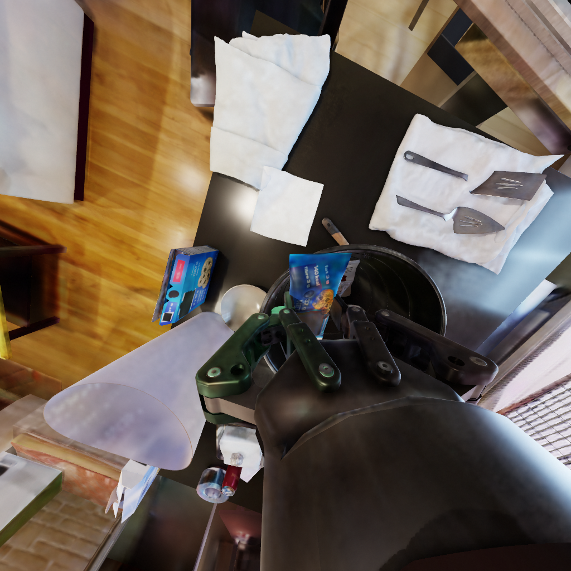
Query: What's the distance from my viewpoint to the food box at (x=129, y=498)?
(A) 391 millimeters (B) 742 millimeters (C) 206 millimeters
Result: (A) 391 millimeters
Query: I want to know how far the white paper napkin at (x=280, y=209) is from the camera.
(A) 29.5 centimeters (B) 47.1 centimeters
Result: (B) 47.1 centimeters
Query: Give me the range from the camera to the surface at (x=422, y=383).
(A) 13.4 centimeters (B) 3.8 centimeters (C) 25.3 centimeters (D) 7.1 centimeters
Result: (D) 7.1 centimeters
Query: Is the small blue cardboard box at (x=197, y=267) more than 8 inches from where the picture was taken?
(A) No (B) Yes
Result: (B) Yes
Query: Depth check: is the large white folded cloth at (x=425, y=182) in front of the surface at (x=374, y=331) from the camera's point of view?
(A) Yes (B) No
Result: (B) No
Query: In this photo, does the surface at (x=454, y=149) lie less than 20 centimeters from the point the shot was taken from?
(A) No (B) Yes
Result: (A) No
